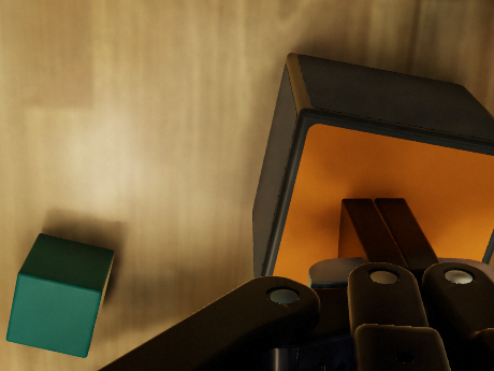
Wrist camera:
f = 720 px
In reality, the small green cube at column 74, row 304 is 26 mm wide.
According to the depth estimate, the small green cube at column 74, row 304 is 214 mm from the camera.
